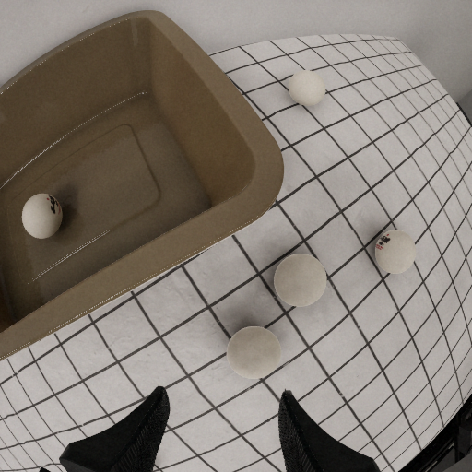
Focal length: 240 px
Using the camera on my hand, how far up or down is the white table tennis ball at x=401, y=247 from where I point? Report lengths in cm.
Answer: up: 7.8
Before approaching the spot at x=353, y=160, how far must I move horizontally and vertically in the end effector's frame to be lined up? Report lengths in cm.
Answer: right: 12.8, up: 15.8
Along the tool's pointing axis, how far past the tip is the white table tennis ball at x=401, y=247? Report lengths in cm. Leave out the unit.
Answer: 6.0
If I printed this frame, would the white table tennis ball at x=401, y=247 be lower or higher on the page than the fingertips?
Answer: higher
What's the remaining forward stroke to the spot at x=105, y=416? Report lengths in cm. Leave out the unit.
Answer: 3.1
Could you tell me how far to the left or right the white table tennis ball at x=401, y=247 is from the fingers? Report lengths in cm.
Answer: right: 14.3
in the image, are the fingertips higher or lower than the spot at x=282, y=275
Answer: lower
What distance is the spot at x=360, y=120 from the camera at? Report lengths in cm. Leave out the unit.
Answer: 22.8
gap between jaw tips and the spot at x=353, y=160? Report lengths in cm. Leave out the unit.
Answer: 23.7
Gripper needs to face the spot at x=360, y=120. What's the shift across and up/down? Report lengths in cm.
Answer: right: 15.3, up: 21.3
